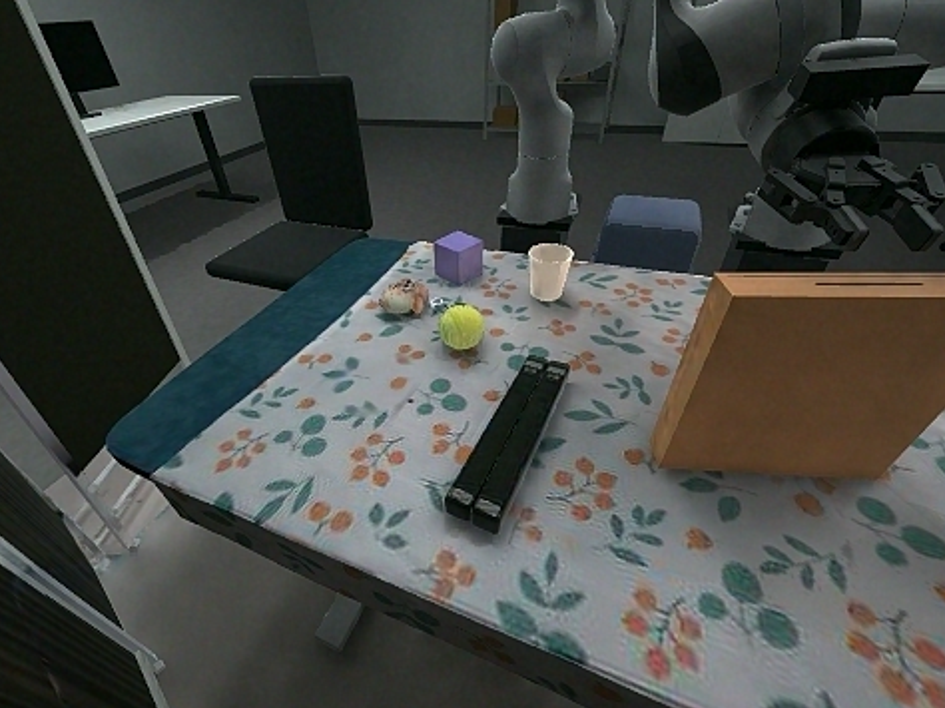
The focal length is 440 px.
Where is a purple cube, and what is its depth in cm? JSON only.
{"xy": [453, 250], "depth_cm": 79.8}
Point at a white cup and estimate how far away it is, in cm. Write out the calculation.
Position in the image: (545, 268)
Edge pixels: (551, 243), (551, 301)
Span in the image = 301 - 243 = 58 px
Actual span ≈ 10.5 cm
Distance from the camera = focal length · actual span / span in the image = 440 · 10.5 / 58 = 79.7 cm
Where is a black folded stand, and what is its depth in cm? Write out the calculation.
Position in the image: (507, 437)
Edge pixels: (486, 428), (535, 451)
Span in the image = √((535 - 486)² + (451 - 428)²) = 54 px
Actual span ≈ 6.1 cm
Distance from the camera = focal length · actual span / span in the image = 440 · 6.1 / 54 = 49.7 cm
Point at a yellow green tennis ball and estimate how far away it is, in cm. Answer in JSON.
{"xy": [467, 334], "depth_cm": 63.9}
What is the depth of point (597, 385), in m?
0.60
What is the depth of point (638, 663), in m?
0.35
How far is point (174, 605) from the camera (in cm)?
111.9
